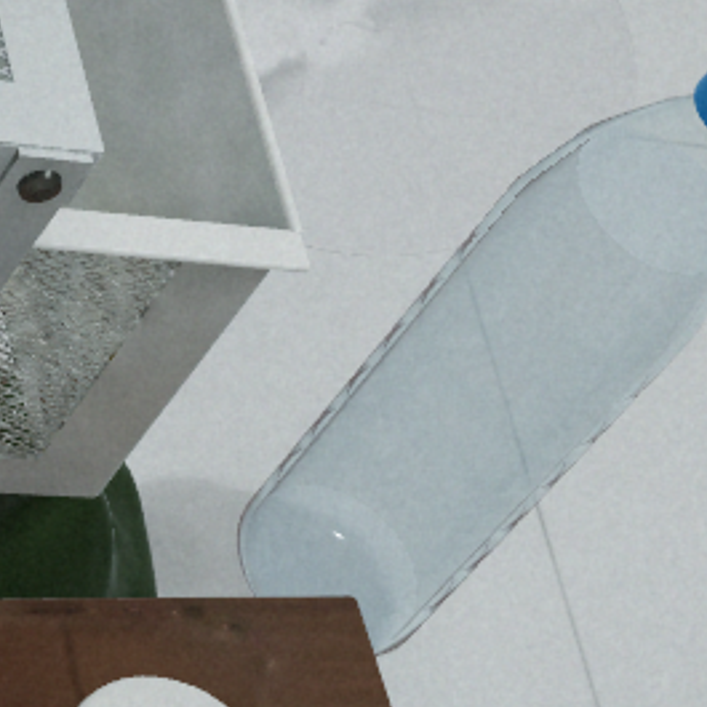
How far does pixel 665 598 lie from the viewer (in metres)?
1.475

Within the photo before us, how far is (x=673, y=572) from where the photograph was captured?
1.487 m

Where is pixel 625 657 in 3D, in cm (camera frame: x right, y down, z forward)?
(11.6, 13.0, 144.4)

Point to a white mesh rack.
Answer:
(78, 36)

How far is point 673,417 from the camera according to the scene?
1545mm

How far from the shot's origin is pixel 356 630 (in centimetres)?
83.6

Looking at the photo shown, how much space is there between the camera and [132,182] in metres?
0.812

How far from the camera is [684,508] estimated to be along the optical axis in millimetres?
1514

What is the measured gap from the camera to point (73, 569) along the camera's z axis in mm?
1130

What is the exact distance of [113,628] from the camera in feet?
2.625
